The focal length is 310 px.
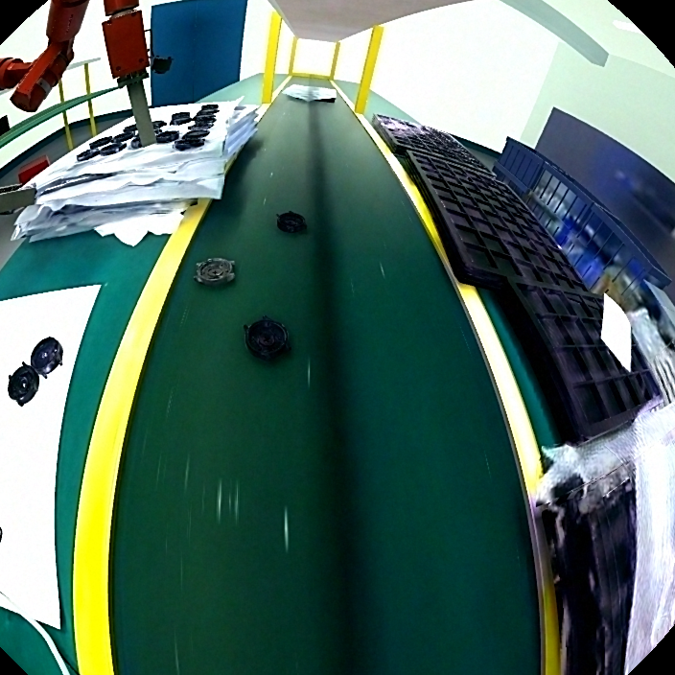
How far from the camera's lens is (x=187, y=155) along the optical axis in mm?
387

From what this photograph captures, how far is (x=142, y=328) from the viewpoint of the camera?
0.31m

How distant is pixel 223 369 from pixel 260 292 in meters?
0.12

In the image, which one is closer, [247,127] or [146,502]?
[146,502]

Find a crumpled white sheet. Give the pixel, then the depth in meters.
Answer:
(129, 227), 0.407 meters

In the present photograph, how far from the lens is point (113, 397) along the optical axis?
25.1cm

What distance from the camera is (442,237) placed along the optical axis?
1.744 ft

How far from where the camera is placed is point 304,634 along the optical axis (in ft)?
0.55

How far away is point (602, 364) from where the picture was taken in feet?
1.22

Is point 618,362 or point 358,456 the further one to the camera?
point 618,362

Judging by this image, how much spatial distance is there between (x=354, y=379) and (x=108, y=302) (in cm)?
32.9

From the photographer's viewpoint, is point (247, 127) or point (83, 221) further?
point (247, 127)

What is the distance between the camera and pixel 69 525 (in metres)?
0.16

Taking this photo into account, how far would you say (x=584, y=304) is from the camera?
18.31 inches

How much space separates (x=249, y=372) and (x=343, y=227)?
1.067 ft

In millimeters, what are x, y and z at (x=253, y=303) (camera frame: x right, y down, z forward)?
(-105, -43, 372)

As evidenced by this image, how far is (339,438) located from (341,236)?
1.123ft

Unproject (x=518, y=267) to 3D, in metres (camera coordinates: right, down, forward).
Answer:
(0.322, -0.125, 0.472)
